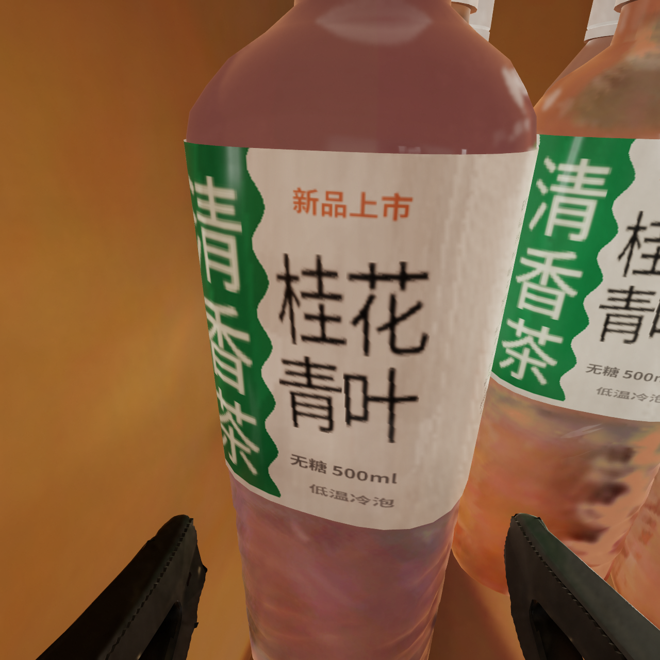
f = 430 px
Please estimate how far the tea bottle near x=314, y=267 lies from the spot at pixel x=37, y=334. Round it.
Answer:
They're about 4 cm apart.
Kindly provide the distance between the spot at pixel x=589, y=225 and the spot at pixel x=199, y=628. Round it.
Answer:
The distance is about 14 cm.
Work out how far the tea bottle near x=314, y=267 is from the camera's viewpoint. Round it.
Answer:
Looks like 6 cm.
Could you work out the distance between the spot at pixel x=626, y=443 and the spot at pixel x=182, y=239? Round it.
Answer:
Estimated: 13 cm.
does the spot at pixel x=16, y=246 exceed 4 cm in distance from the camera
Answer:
Yes
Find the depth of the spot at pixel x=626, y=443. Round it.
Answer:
I'd say 12 cm.
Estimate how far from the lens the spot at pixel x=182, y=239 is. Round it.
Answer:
9 cm, roughly.
